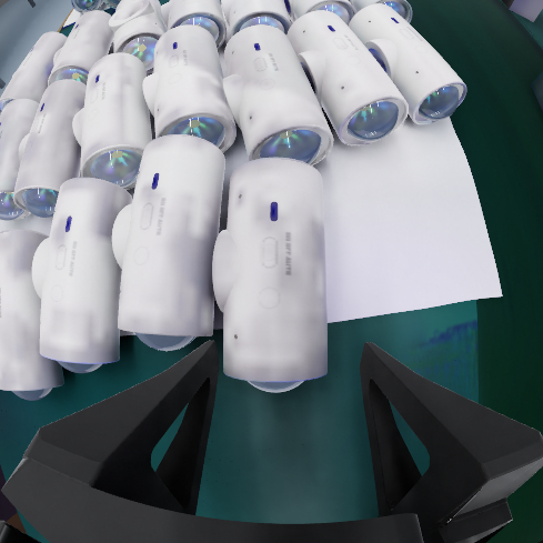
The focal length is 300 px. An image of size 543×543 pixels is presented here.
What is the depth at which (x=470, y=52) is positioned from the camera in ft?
0.646

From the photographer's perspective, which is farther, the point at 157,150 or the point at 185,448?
the point at 157,150

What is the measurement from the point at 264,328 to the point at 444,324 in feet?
0.380

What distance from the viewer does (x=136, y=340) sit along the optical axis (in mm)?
163

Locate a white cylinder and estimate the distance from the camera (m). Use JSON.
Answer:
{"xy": [268, 342], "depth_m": 0.111}

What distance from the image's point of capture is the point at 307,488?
0.143 metres

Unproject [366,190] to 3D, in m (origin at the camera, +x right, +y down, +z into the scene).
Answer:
(0.059, -0.050, 0.171)

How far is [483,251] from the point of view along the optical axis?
0.161 metres

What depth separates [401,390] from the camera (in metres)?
0.070

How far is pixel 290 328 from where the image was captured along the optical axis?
0.369ft

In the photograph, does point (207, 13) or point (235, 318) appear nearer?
point (235, 318)

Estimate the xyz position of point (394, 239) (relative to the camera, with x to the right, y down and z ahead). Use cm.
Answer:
(7.4, -1.9, 16.5)

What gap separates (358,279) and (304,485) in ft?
0.422

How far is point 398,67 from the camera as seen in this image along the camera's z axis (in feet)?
0.487

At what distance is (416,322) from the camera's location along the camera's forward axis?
157 mm

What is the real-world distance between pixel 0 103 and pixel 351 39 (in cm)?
31.1

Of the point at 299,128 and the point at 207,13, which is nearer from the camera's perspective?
the point at 299,128

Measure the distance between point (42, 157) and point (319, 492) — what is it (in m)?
0.268
